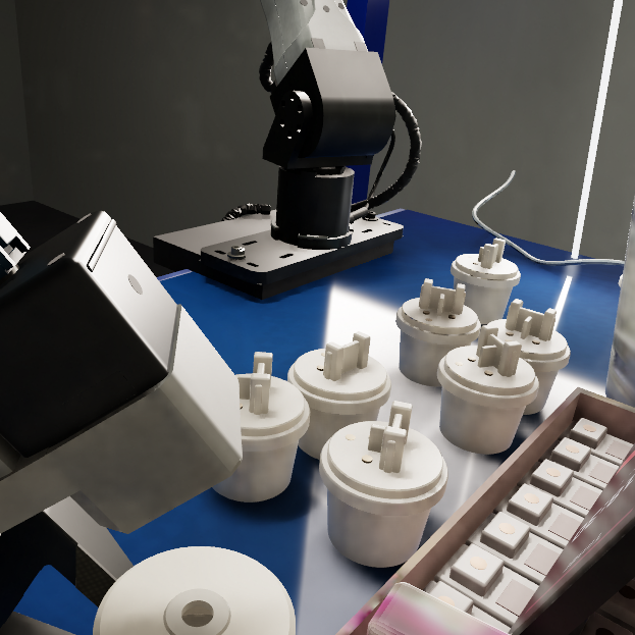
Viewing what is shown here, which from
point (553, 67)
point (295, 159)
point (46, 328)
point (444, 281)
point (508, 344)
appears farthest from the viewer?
point (553, 67)

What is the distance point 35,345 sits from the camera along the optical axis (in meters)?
0.098

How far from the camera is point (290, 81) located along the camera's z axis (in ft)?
1.604

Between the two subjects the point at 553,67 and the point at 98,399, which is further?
the point at 553,67

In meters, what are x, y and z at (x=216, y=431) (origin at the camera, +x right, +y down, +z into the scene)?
(-0.017, 0.019, 0.109)

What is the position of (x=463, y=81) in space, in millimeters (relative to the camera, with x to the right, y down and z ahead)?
(384, -624, 1726)

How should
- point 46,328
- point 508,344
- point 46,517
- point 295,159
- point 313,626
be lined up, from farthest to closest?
point 295,159, point 508,344, point 313,626, point 46,517, point 46,328

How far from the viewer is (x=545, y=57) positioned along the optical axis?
1583 millimetres

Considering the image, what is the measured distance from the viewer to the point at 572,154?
160.6 centimetres

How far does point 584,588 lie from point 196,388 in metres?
0.123

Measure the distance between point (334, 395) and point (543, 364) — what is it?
0.410ft

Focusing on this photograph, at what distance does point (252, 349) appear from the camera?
416 millimetres

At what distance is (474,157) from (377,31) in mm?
1024

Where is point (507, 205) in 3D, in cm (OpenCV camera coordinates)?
(50.5, -29.9, 174.4)

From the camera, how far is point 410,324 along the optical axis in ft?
1.241

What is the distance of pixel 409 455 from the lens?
0.254 metres

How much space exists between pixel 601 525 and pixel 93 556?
146 millimetres

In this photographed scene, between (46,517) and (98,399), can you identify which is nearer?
(98,399)

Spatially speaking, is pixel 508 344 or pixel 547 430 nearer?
pixel 547 430

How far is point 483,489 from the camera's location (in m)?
0.249

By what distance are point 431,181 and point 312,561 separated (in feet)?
5.611

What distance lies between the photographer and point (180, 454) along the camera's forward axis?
0.353ft

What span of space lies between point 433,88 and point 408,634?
1.779m
